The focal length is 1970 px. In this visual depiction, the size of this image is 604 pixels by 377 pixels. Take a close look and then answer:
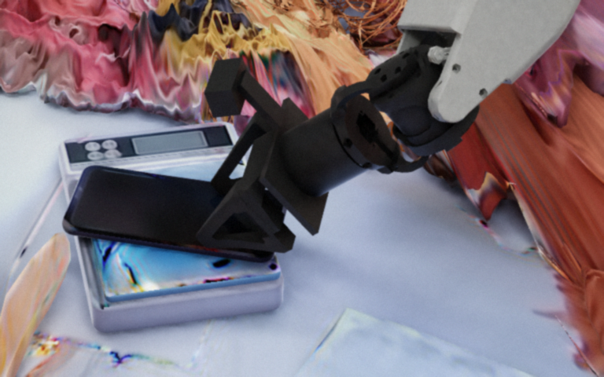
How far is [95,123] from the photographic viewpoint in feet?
5.766

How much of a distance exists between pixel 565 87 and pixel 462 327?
0.225 metres

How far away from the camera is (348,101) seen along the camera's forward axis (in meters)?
1.491

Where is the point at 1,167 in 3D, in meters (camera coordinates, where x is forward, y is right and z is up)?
(1.708, -0.260, 0.018)

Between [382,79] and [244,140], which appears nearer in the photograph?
[382,79]

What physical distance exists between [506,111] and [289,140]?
0.773 feet

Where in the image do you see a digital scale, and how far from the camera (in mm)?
(169,290), 1550 mm

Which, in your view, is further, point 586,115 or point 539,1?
point 586,115

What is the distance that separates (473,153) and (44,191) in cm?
36.9

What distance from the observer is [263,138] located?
5.067 ft

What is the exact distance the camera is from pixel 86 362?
60.58 inches

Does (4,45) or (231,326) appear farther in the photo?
(4,45)

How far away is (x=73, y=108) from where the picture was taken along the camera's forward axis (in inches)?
69.69

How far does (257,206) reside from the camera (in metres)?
1.508

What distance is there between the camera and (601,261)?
1.626m

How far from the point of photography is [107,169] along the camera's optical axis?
5.381 ft

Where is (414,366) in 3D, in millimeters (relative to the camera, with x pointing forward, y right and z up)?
(1543, 88, -140)

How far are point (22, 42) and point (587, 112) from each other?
525 millimetres
